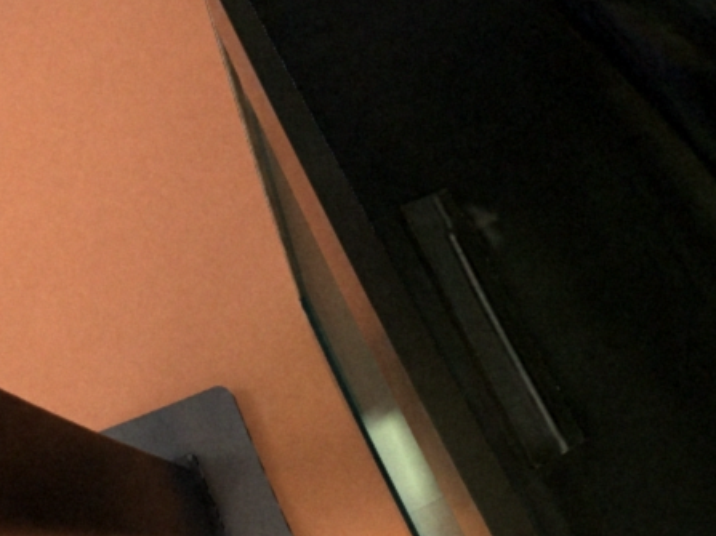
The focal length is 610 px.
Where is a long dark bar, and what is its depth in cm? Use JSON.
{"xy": [537, 426], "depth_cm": 22.7}
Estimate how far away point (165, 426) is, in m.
1.11
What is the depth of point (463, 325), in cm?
25.2
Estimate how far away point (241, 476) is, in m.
1.06
